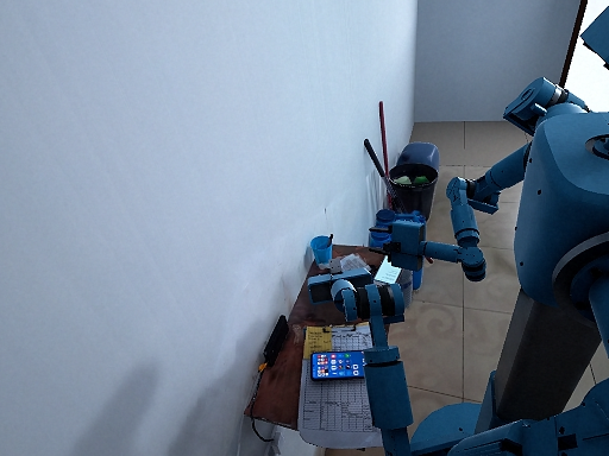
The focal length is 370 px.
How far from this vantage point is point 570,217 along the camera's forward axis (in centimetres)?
47.4

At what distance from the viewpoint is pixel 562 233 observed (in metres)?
0.493

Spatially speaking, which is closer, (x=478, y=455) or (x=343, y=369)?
(x=478, y=455)

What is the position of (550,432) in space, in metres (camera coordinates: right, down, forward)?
(0.251, 0.210, 0.374)

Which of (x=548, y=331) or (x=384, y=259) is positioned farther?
(x=384, y=259)

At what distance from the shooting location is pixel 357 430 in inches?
31.93

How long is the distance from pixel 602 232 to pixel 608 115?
26.8 centimetres

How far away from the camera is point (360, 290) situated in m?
0.638

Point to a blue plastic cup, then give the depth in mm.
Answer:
[318,251], 1198 mm

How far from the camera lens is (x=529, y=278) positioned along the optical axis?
1.973ft

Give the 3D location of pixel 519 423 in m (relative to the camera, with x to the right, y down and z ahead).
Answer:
(0.247, 0.225, 0.421)

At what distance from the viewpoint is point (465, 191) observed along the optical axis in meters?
1.169

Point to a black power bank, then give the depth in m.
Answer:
(281, 331), 1.025 m

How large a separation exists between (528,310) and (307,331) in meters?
0.561

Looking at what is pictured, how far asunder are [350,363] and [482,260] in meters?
0.445

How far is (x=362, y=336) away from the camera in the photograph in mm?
1019

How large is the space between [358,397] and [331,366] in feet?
0.332

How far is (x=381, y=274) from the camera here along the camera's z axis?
1.185 m
